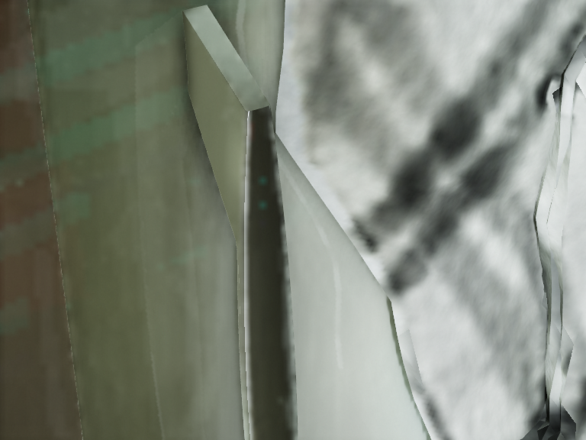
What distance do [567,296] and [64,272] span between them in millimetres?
143

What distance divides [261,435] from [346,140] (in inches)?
2.96

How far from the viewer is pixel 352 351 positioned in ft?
1.286

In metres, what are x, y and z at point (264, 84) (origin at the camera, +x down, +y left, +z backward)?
(-0.033, 0.007, -0.342)

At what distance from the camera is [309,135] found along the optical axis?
342mm

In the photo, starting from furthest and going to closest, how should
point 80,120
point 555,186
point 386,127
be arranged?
1. point 555,186
2. point 386,127
3. point 80,120

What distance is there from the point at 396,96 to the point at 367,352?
0.085 m

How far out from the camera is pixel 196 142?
0.337 meters

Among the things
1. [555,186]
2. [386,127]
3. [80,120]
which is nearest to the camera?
[80,120]

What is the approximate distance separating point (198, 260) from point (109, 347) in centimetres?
3.0

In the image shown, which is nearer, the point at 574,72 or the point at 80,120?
the point at 80,120

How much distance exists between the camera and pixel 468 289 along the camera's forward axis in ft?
1.255

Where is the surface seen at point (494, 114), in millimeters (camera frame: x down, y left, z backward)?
(-27, -51, -361)

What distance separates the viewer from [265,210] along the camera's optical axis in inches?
12.63

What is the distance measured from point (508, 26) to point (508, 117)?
0.084 ft

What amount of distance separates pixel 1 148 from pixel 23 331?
0.046 metres

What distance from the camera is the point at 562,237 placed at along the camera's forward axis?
383 mm

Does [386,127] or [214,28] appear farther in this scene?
[386,127]

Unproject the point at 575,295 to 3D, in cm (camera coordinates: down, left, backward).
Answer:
(2.1, -7.8, -39.1)

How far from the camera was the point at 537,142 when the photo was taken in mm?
375

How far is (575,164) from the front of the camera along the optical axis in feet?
1.216

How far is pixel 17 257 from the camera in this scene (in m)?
0.318

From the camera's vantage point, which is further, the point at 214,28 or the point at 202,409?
the point at 202,409
